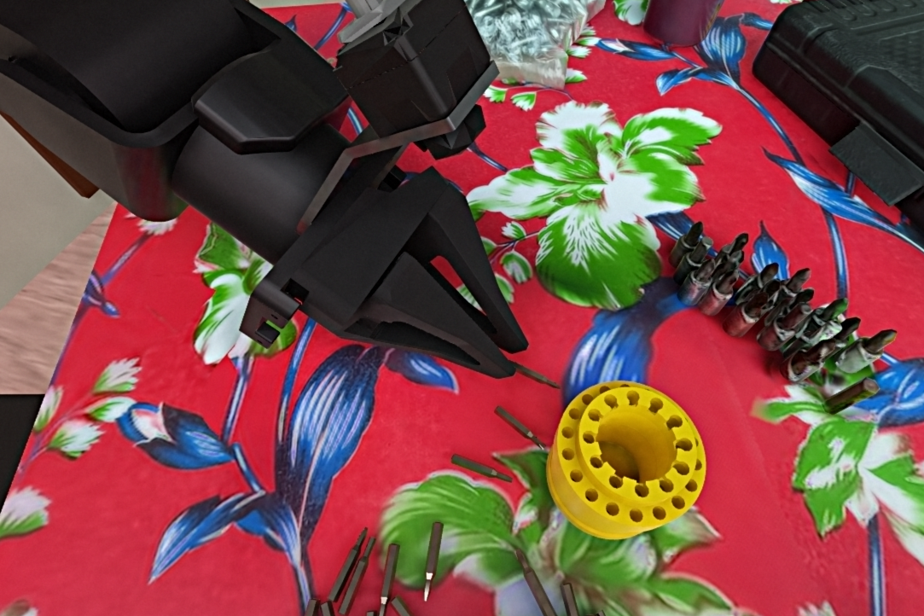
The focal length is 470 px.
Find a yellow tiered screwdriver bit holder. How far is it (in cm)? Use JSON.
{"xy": [615, 463], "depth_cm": 19.7}
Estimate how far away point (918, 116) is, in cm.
25.3
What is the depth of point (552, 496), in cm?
19.3
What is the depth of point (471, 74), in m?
0.111
